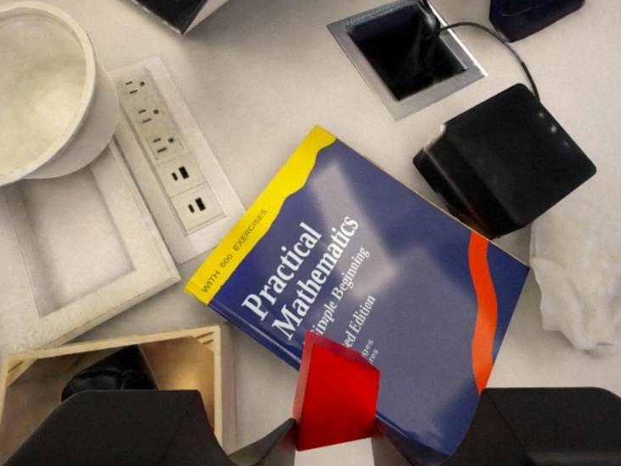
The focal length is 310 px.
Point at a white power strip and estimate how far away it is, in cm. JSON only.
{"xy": [194, 191], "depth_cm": 30.4}
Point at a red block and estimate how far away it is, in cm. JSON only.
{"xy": [339, 402], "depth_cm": 12.9}
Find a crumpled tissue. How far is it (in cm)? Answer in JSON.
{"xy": [566, 234], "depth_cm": 33.9}
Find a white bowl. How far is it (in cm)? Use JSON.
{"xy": [23, 90], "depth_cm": 28.6}
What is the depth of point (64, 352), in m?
0.198
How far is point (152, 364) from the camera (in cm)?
25.1
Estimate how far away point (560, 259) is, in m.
0.310
